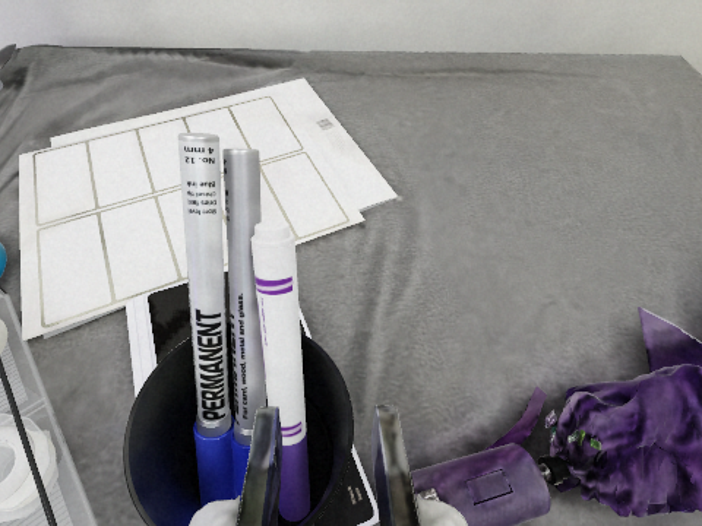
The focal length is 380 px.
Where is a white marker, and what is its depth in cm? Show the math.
Pixel: (288, 363)
Edges: (260, 334), (299, 331)
Span in the image = √((299 − 260)² + (334 − 331)²) = 39 px
Real span ≈ 1.5 cm
Depth = focal length × real span / span in the image = 380 × 1.5 / 39 = 14.6 cm
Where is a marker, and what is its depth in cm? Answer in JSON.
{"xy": [214, 339], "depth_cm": 14.4}
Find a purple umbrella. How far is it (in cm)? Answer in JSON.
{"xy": [701, 428], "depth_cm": 19.9}
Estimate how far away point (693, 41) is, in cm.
51.4
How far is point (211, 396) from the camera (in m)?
0.152
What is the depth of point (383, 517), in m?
0.102
